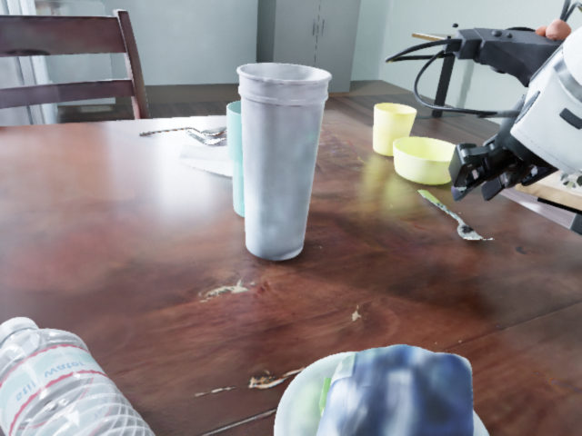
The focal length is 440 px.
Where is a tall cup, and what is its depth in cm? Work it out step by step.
Pixel: (281, 201)
Endpoints: (284, 63), (284, 259)
Size in the image = 259 - 63 = 196 px
Physical size ≈ 21.2 cm
Distance = focal length · physical size / size in the image = 440 · 21.2 / 196 = 47.6 cm
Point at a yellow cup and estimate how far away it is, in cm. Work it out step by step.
Pixel: (388, 130)
Endpoints: (373, 129), (410, 130)
Size in the image = √((410 - 373)² + (130 - 129)²) = 37 px
Physical size ≈ 6.7 cm
Distance = focal length · physical size / size in the image = 440 · 6.7 / 37 = 79.7 cm
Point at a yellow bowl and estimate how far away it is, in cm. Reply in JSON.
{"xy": [436, 153], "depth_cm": 78.6}
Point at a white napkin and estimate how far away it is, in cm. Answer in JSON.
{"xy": [195, 160], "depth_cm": 73.8}
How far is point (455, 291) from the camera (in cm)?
46.9
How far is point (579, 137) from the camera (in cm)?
36.3
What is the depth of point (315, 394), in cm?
31.0
